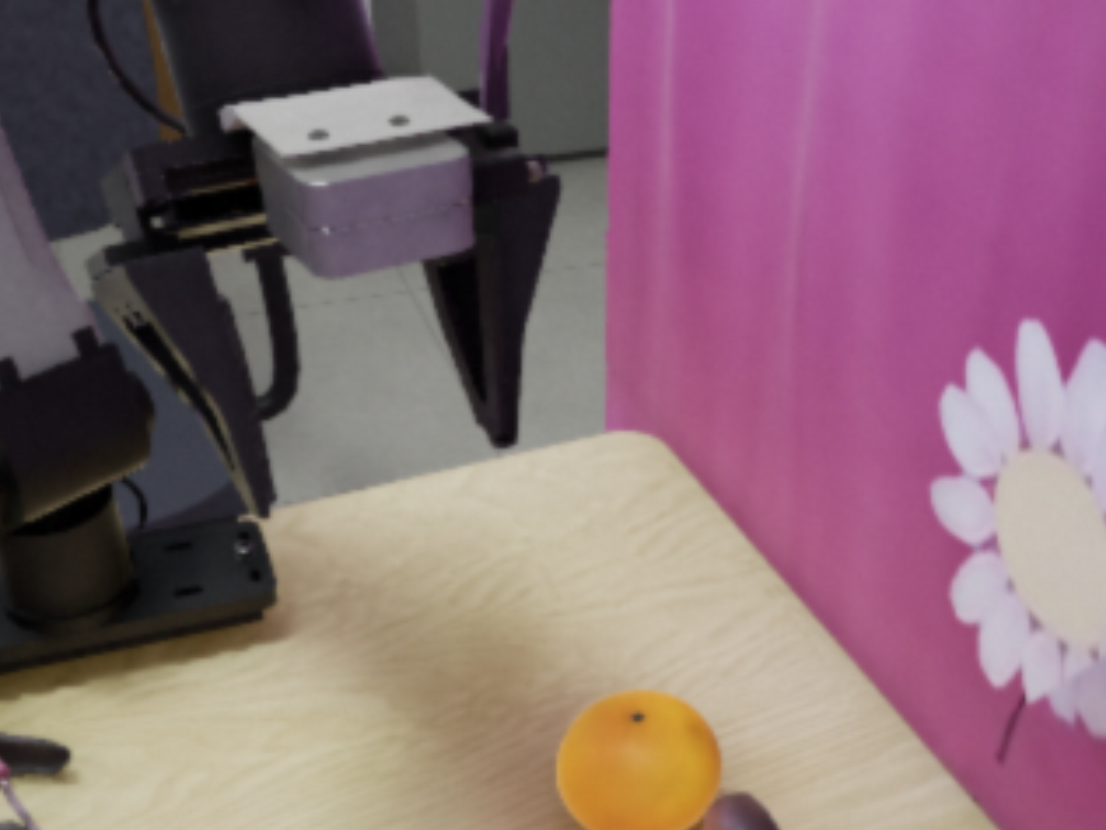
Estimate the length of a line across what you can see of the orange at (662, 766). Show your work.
Physical size ≈ 7.4 cm
Endpoints: (556, 766), (721, 766)
Size in the image = 721 - 556 = 165 px
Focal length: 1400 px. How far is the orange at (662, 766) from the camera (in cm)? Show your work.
Depth = focal length · physical size / size in the image = 1400 · 7.4 / 165 = 62.8 cm
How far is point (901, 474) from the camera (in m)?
0.674
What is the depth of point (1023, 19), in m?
0.527
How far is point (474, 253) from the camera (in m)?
0.412
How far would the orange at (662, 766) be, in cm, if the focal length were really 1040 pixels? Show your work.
Depth = focal length · physical size / size in the image = 1040 · 7.4 / 165 = 46.6 cm
